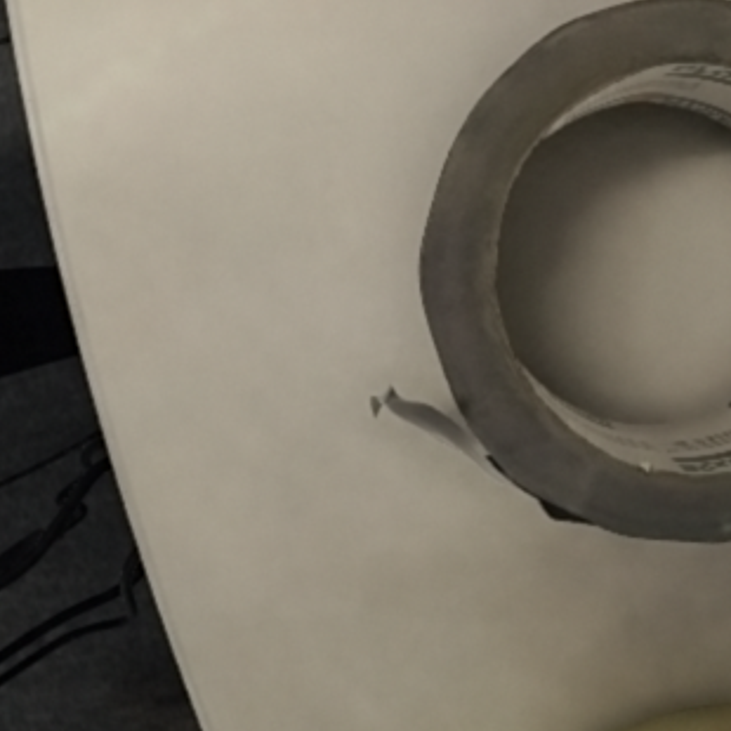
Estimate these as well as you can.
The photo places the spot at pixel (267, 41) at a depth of 8.2 in.
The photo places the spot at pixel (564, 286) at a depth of 8.3 in.
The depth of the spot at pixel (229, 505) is 8.8 in.
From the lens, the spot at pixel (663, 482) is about 6.5 in away.
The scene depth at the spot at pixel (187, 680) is 9.1 in.
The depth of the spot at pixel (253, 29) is 8.2 in.
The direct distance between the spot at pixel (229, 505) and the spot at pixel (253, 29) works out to 4.4 in.
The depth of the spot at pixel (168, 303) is 8.6 in.
